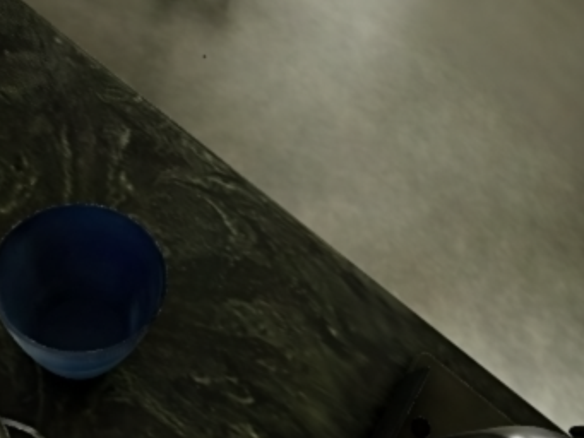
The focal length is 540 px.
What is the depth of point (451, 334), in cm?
159.0
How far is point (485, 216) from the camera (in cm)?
183.5
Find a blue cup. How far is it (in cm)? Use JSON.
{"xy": [110, 290], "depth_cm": 37.4}
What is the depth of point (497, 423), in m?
0.473
